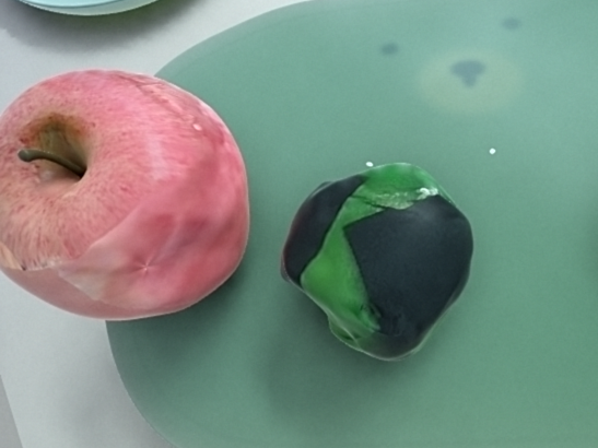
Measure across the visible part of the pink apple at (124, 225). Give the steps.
Physical size: about 6.8 cm
Edge pixels: (124, 71), (124, 319)
Size in pixels = 319 - 71 = 248 px
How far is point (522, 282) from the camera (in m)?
0.13
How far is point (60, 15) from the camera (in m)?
0.26
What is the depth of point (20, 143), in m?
0.09
